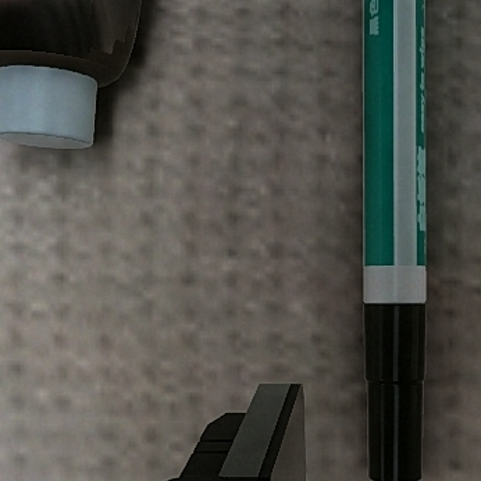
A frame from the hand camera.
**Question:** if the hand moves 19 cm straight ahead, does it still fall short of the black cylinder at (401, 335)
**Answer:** no

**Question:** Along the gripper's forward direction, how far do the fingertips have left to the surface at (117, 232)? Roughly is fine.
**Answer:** approximately 10 cm

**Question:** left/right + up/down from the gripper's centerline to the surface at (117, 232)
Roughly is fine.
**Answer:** left by 7 cm, then up by 2 cm

